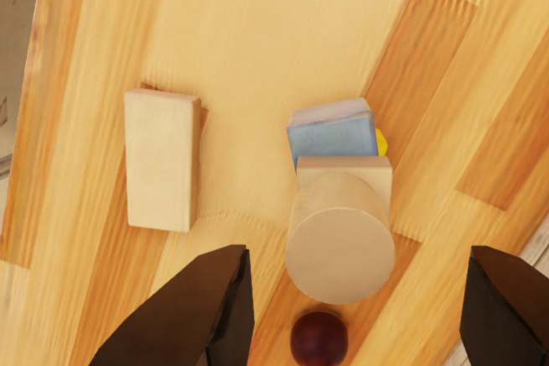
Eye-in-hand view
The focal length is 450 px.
Give me the depth of the blue block at [314, 138]. Answer in centimetres. 14.9 centimeters.
What is the two-direction offset between the gripper axis and the wooden block at [381, 182] (centimetres)? Go 1.0 centimeters right and 1.1 centimeters up.
The blue block at [314, 138] - up or down from the gripper axis in the wrist image? Direction: up.
Please say if the blue block at [314, 138] is on the left or right of the tool. Left.
